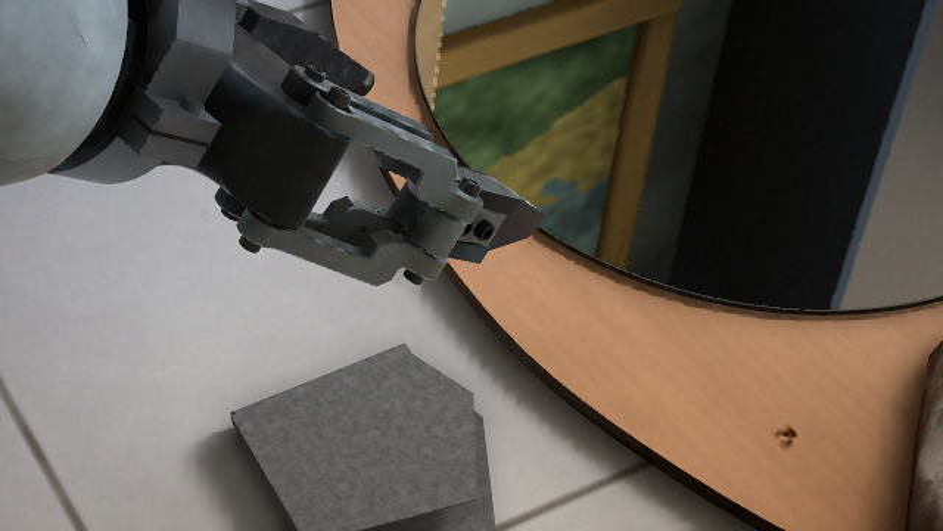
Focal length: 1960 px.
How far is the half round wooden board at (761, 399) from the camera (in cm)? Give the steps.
Actual span ≈ 16.0 cm
Endpoints: (517, 357), (916, 427)
Apparent span = sqrt((916 - 517)^2 + (427 - 357)^2) = 405 px
Distance = focal length * actual span / apparent span = 1960 * 16.0 / 405 = 77.4 cm
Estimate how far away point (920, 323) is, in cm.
81.6
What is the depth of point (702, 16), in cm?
94.4
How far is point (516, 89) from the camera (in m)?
0.894
